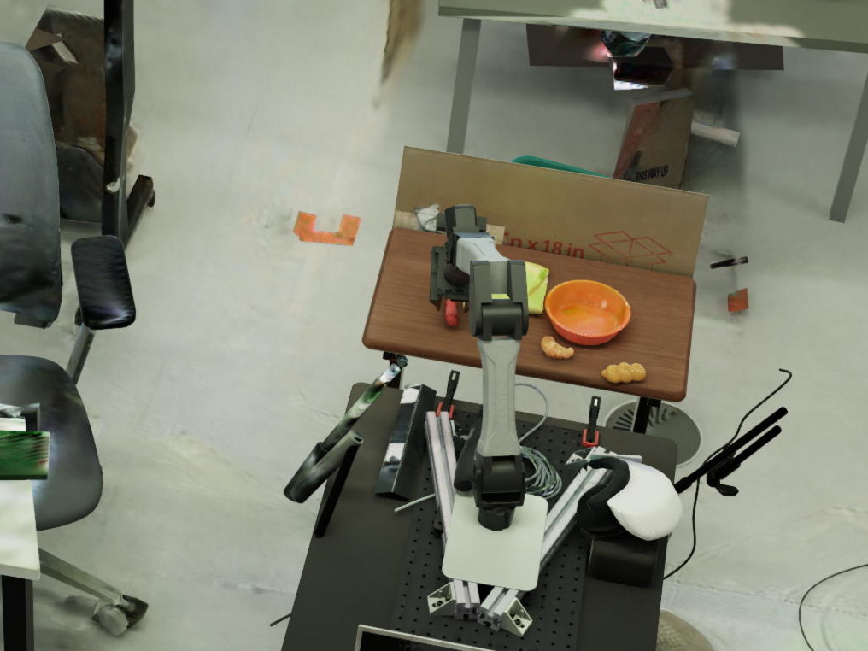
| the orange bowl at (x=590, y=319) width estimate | 0.16 m |
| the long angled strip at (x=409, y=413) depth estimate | 4.20 m |
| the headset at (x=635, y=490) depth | 3.94 m |
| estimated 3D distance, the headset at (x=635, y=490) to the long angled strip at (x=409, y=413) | 0.48 m |
